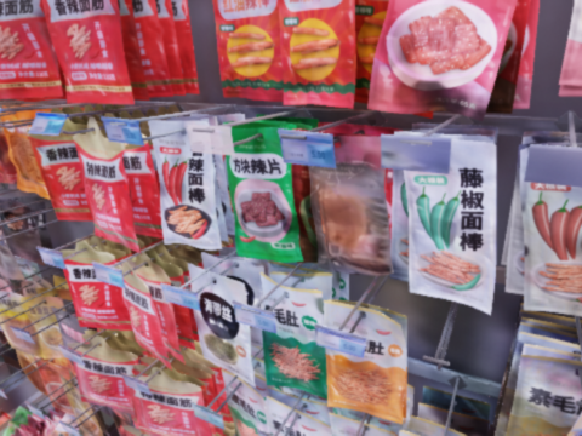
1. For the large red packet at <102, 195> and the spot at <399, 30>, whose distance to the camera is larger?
Comparing how far the large red packet at <102, 195> and the spot at <399, 30> are from the camera, the farther is the large red packet at <102, 195>.
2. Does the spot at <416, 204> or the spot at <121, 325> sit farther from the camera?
Of the spot at <416, 204> and the spot at <121, 325>, the more distant from the viewpoint is the spot at <121, 325>.
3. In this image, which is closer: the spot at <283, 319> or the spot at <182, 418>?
Of the spot at <283, 319> and the spot at <182, 418>, nearest the camera position is the spot at <283, 319>.
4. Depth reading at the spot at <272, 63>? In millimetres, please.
The distance from the camera to the spot at <272, 63> is 830 mm.
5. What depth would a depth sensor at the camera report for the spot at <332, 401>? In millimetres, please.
The spot at <332, 401> lies at roughly 869 mm from the camera.
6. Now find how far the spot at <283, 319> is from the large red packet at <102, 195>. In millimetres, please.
The estimated distance from the spot at <283, 319> to the large red packet at <102, 195> is 455 mm.
